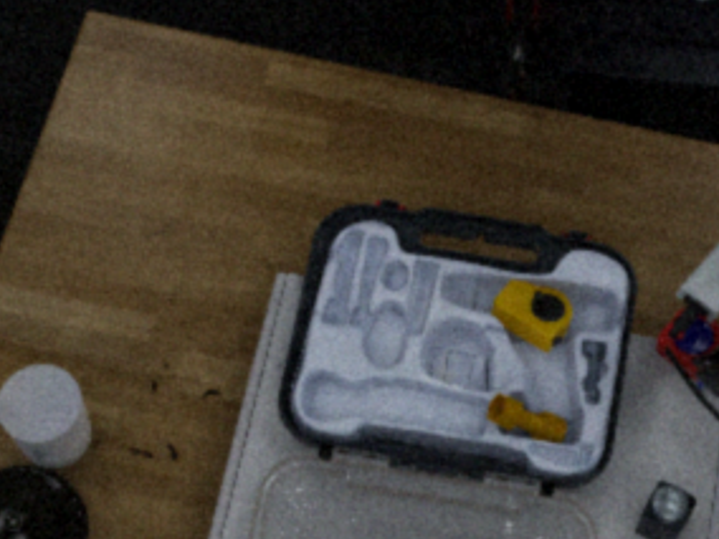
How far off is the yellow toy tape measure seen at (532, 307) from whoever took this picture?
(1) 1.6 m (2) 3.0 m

(1)

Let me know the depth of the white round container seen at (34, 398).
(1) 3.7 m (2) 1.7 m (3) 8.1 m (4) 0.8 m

(2)

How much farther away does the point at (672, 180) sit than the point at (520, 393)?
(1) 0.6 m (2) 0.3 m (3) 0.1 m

(2)

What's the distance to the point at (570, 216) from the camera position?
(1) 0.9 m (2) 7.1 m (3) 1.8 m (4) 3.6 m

(3)

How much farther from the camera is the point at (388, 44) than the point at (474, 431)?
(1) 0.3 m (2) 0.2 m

(1)

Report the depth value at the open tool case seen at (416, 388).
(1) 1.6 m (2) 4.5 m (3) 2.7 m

(1)

